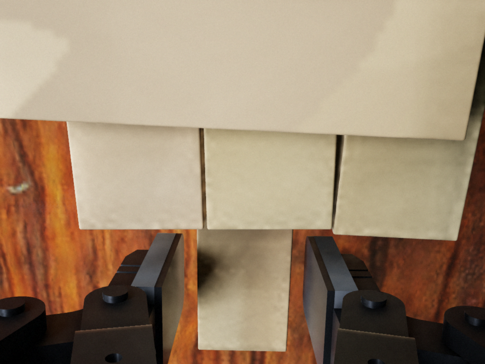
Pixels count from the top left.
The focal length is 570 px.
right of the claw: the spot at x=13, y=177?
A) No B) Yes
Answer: A)
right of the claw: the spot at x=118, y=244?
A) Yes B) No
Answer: B)
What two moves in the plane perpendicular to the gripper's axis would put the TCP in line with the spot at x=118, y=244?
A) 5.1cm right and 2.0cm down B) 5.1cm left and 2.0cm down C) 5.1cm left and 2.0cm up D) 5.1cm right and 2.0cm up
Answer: B)
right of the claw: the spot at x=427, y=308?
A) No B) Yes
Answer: B)
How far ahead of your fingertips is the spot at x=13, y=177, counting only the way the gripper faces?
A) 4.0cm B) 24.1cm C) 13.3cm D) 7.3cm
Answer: D)
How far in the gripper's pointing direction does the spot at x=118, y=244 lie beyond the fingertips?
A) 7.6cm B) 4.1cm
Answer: A)
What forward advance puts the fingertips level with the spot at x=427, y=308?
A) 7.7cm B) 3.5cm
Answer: A)
